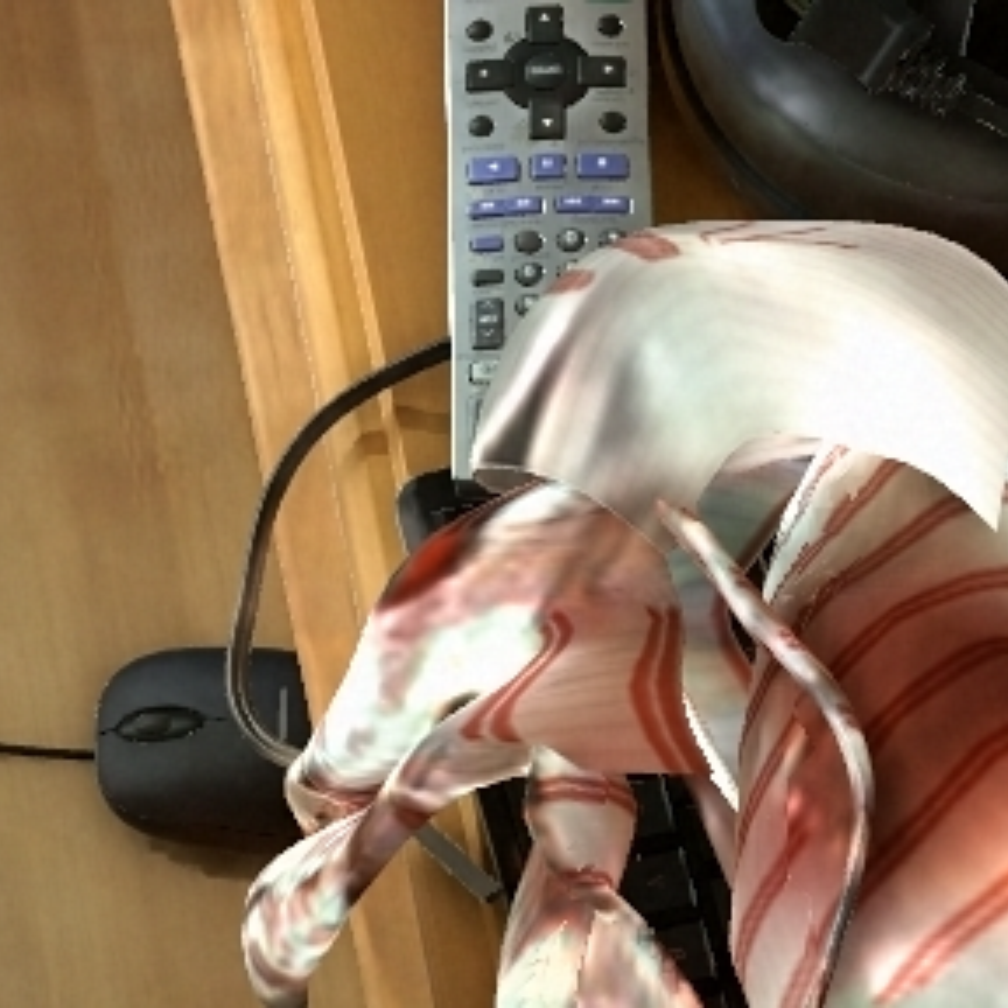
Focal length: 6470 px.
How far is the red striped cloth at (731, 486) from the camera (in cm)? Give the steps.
Real span ≈ 15.4 cm
Edges: (731, 221), (731, 885)
Span in the image = 885 − 221 = 664 px
Depth = focal length × real span / span in the image = 6470 × 15.4 / 664 = 150.1 cm
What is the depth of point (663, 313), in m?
1.449
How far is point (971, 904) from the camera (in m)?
1.411
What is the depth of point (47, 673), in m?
2.019
